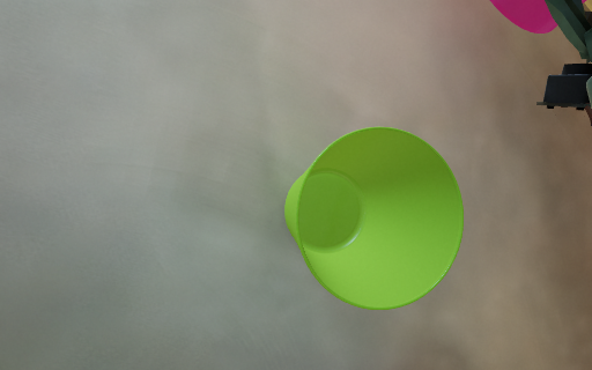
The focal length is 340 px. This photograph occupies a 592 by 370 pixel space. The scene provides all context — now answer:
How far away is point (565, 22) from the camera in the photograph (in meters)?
0.16

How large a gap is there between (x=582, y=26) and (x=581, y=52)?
0.01 m

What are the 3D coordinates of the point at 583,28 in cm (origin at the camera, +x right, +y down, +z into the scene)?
(14.0, -7.6, 16.6)

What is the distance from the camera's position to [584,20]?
16.9 centimetres

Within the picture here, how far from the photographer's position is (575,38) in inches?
6.44

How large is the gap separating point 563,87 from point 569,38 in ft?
0.15

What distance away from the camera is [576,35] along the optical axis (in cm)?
16.2

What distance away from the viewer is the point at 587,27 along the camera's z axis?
170 millimetres

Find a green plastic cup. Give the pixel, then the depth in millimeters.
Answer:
(374, 234), 214 millimeters

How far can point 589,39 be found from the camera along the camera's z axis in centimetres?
16.2

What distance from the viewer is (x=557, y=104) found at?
0.20m

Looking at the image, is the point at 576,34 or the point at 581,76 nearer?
the point at 576,34

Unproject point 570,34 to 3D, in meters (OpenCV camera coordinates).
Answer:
(0.132, -0.073, 0.163)

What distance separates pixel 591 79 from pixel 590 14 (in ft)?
0.12

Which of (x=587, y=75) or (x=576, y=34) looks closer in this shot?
(x=576, y=34)

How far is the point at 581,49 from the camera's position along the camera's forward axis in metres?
0.17
